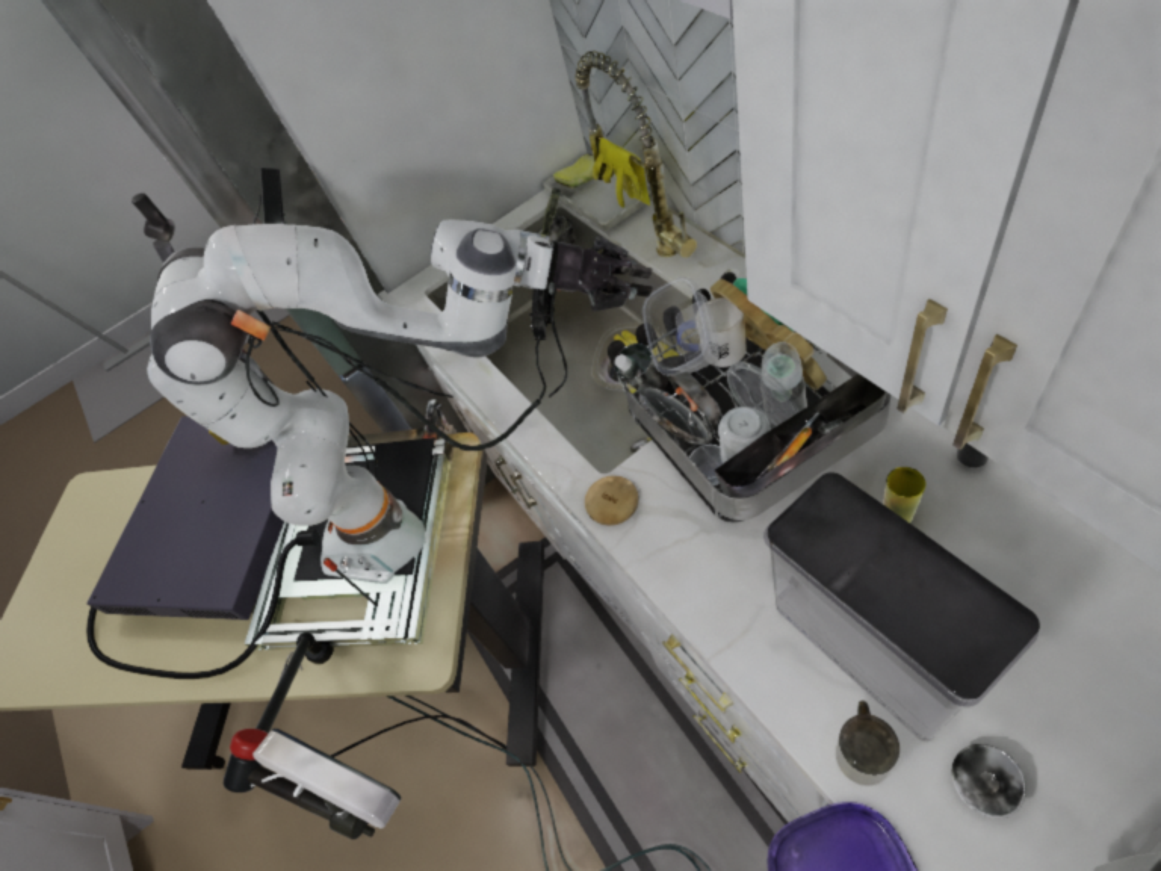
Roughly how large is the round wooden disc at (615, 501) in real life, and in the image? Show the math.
Physical size ≈ 9.5 cm
Edge pixels: (585, 501), (639, 501)
Apparent size = 639 − 585 = 54 px
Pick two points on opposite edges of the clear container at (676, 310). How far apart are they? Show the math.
Physical size ≈ 11.3 cm
Edge pixels: (647, 334), (713, 317)
Apparent size = √((713 − 647)² + (334 − 317)²) = 68 px
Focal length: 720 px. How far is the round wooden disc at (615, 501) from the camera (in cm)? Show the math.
Depth = focal length × physical size ÷ apparent size = 720 × 9.5 ÷ 54 = 126.7 cm
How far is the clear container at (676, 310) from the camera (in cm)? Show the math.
Depth = focal length × physical size ÷ apparent size = 720 × 11.3 ÷ 68 = 119.6 cm
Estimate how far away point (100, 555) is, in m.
1.697
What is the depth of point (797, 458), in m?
1.064
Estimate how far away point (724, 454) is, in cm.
115.3
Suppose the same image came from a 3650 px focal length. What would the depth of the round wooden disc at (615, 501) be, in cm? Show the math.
Depth = focal length × physical size ÷ apparent size = 3650 × 9.5 ÷ 54 = 642.1 cm
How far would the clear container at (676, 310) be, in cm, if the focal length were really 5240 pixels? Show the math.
Depth = focal length × physical size ÷ apparent size = 5240 × 11.3 ÷ 68 = 870.8 cm
